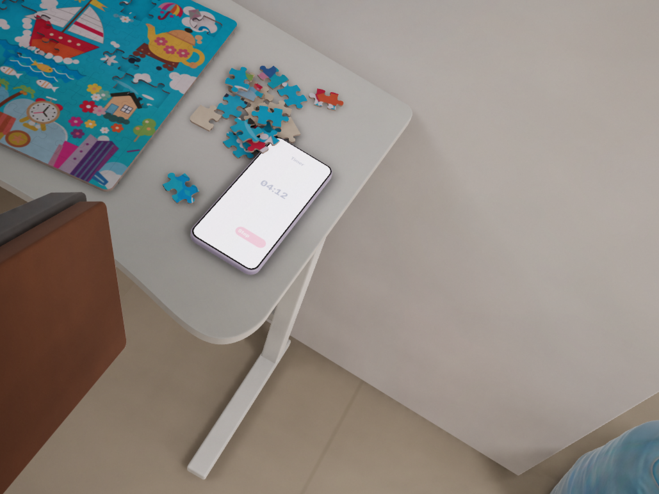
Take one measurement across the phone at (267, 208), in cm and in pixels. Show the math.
Physical size ≈ 8.2 cm
Edge pixels: (233, 182), (292, 228)
Size in the image = √((292 − 233)² + (228 − 182)²) = 75 px
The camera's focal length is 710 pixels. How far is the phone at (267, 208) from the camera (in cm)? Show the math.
Distance = focal length × physical size / size in the image = 710 × 8.2 / 75 = 77.6 cm
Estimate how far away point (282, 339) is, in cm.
137.7
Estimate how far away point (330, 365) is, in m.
1.533
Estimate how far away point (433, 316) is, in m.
1.230
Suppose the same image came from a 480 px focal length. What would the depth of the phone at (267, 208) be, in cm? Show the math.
Distance = focal length × physical size / size in the image = 480 × 8.2 / 75 = 52.5 cm
